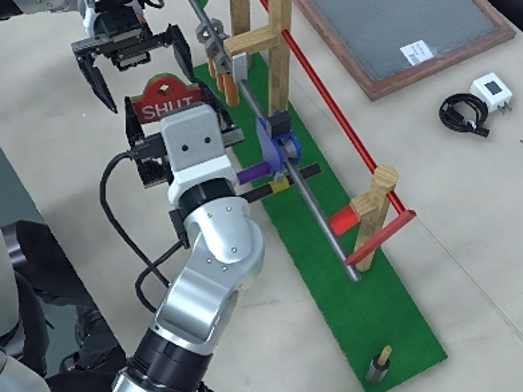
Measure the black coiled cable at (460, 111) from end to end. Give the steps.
Real size ≈ 6.7 cm
Edges: (440, 108), (486, 117)
Size in pixels = √((486 − 440)² + (117 − 108)²) = 47 px
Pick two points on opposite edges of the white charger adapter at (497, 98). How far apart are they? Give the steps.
Real size ≈ 6.6 cm
Edges: (478, 78), (510, 112)
Size in pixels = √((510 − 478)² + (112 − 78)²) = 47 px
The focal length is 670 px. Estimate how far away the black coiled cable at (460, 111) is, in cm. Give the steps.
Depth = focal length × real size ÷ size in pixels = 670 × 6.7 ÷ 47 = 95.5 cm
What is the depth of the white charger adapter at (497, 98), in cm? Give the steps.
Depth = focal length × real size ÷ size in pixels = 670 × 6.6 ÷ 47 = 94.1 cm
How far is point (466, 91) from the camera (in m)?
1.003
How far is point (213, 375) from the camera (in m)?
0.769
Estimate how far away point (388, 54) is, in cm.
101.5
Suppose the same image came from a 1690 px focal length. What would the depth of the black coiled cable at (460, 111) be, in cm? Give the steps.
Depth = focal length × real size ÷ size in pixels = 1690 × 6.7 ÷ 47 = 240.9 cm
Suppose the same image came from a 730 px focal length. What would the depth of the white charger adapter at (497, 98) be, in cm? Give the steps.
Depth = focal length × real size ÷ size in pixels = 730 × 6.6 ÷ 47 = 102.5 cm
